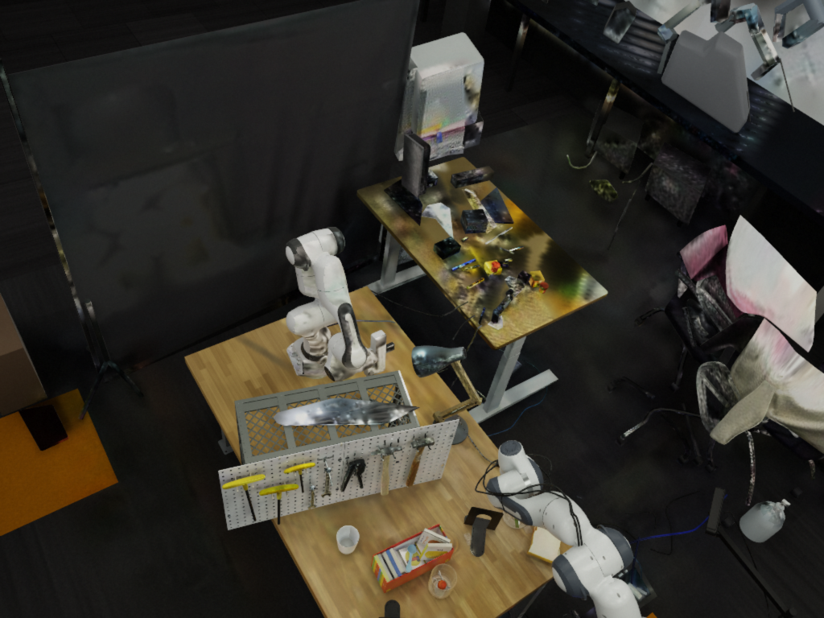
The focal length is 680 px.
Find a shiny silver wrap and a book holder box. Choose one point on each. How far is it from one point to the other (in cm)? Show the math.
Shiny silver wrap: at (314, 417), depth ~ 226.9 cm
Book holder box: at (405, 543), depth ~ 238.9 cm
Difference in the image plane ~ 55.3 cm
Depth difference = 238.9 - 226.9 = 12.0 cm
Distance = sqrt(difference in the image plane**2 + depth difference**2) = sqrt(55.3**2 + 12.0**2) = 56.6 cm
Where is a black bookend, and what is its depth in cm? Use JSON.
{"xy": [475, 547], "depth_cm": 246.9}
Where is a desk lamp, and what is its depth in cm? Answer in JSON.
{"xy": [423, 357], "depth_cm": 243.6}
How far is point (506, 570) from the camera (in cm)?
243.1
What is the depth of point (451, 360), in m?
2.428
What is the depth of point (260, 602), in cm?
293.3
